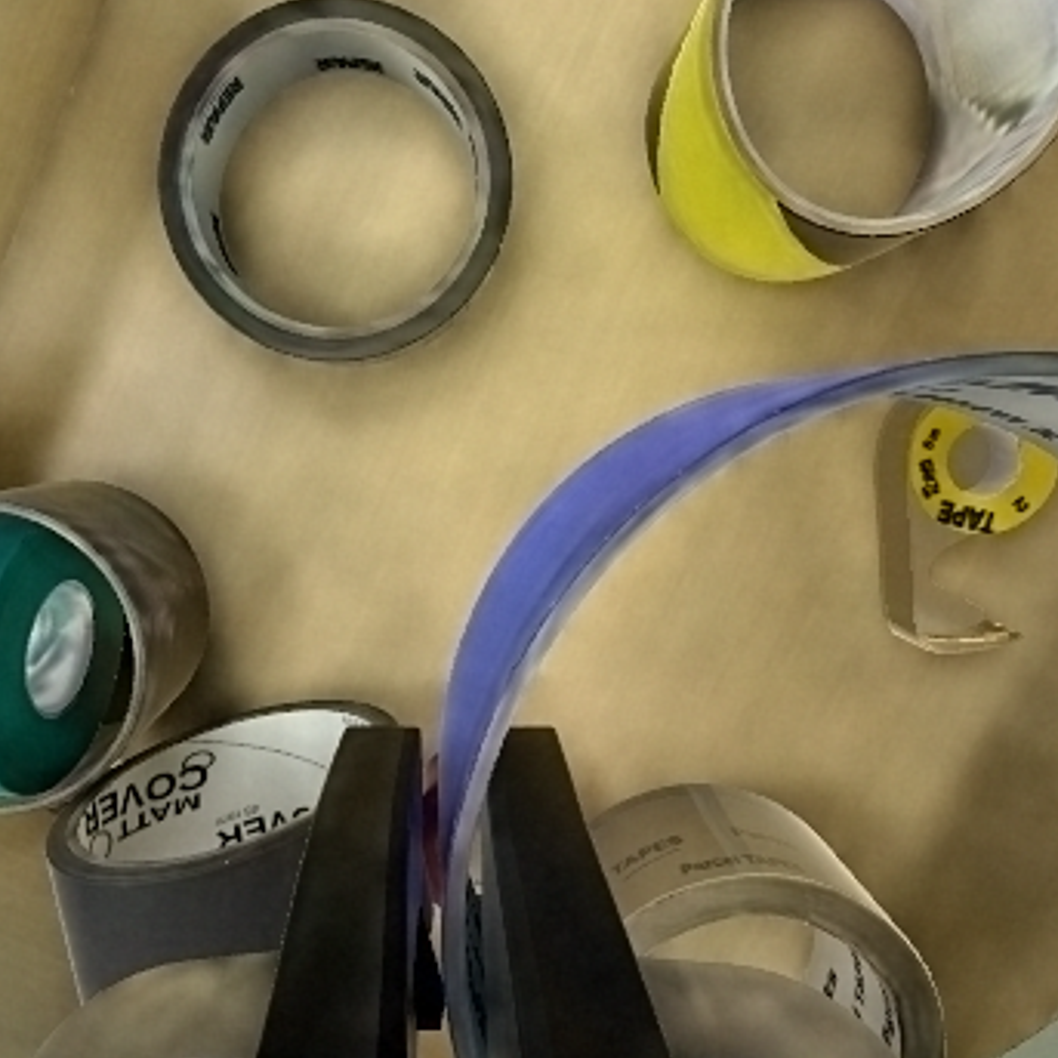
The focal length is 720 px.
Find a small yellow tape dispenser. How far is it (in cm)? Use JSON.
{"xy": [988, 485], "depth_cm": 21.6}
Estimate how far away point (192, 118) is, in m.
0.192
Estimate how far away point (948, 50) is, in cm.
20.1
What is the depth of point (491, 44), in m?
0.213
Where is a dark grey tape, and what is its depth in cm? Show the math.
Location: (263, 63)
Edge pixels: (255, 342), (418, 15)
Size in the image = sqrt((418 - 255)**2 + (342 - 15)**2) = 365 px
Physical size ~ 9.5 cm
Distance from the camera = focal length * physical size / size in the image = 720 * 9.5 / 365 = 18.7 cm
